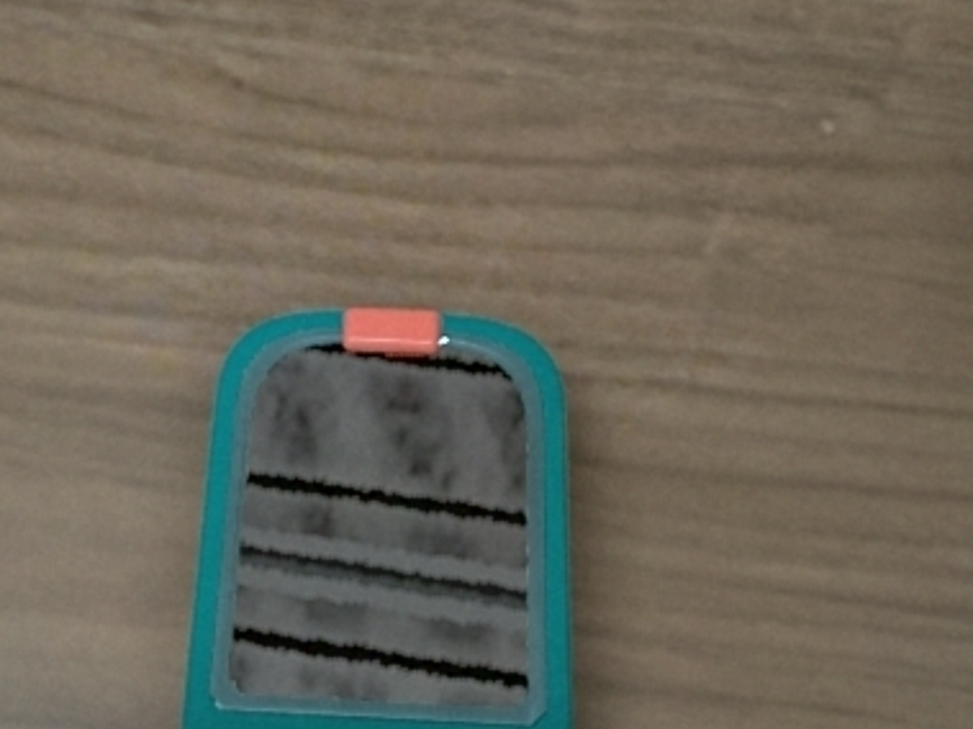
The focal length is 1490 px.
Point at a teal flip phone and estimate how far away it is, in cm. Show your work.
Location: (355, 437)
Edges: (185, 688), (572, 701)
Span in pixels = √((572 - 185)² + (701 - 688)²) = 387 px
Real span ≈ 5.0 cm
Depth = focal length · real span / span in pixels = 1490 · 5.0 / 387 = 19.3 cm
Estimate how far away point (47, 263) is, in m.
0.25
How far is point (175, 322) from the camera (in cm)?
24.4
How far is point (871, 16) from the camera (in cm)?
26.4
